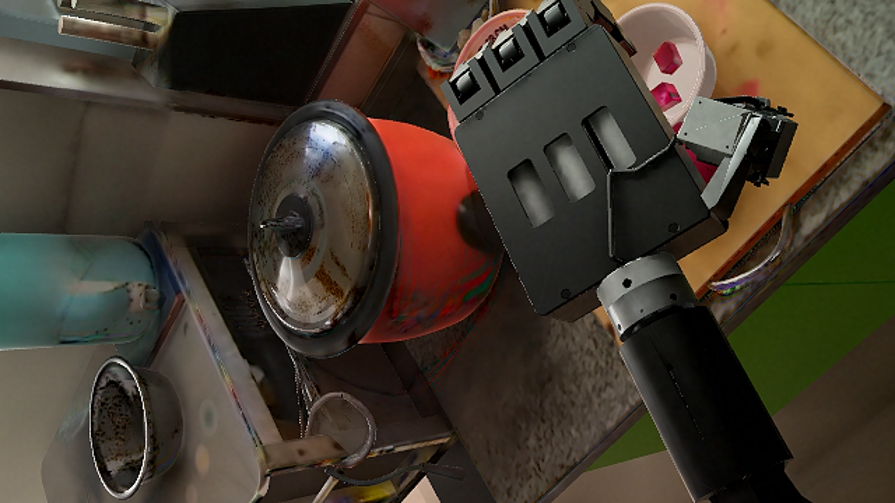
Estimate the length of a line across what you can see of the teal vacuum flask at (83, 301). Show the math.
Actual size ~ 13.3 cm
Edges: (83, 235), (83, 345)
Size in the image = 345 - 235 = 110 px
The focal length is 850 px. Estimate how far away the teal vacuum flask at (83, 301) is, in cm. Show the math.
Distance from the camera = focal length * actual size / size in the image = 850 * 13.3 / 110 = 102.8 cm
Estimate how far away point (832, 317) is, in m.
1.150
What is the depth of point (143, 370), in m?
1.025
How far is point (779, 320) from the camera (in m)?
1.030
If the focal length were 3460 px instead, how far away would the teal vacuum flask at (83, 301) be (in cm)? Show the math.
Distance from the camera = focal length * actual size / size in the image = 3460 * 13.3 / 110 = 418.3 cm
